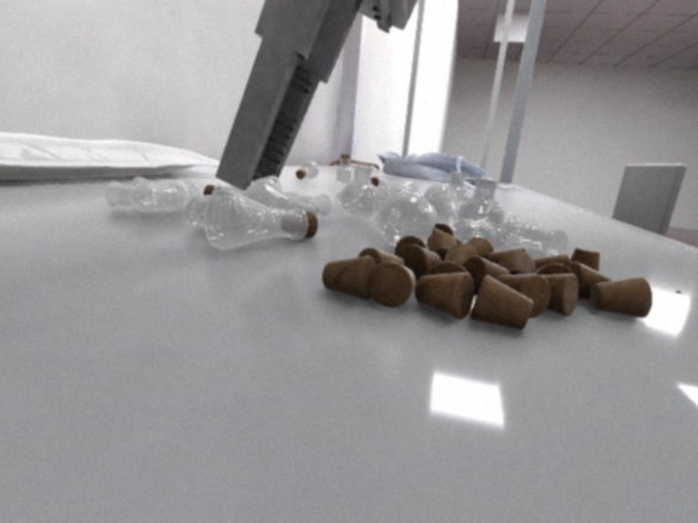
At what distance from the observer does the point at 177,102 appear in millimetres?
414

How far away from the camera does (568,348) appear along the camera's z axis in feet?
0.21

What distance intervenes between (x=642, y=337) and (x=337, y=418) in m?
0.06

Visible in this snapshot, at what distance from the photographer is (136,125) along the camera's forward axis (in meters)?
0.37

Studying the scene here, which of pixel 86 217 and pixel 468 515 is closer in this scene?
pixel 468 515

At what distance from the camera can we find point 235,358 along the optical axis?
53mm

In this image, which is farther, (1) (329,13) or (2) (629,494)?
(1) (329,13)

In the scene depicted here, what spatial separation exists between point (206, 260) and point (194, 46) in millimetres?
426

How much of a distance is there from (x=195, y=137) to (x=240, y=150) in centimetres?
34.1

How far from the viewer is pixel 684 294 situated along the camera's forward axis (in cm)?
9.9

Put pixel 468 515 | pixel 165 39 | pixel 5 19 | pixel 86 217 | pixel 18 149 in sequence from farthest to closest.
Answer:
pixel 165 39
pixel 5 19
pixel 18 149
pixel 86 217
pixel 468 515

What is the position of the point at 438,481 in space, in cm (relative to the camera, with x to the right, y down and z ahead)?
(0.8, 2.0, 3.5)

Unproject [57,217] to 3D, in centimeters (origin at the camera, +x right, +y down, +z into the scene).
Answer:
(-9.2, -1.4, 12.7)

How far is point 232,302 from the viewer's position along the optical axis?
0.07 metres

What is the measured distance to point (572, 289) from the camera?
0.252 ft

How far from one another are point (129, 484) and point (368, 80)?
1.26m

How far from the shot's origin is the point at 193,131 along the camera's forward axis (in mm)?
444
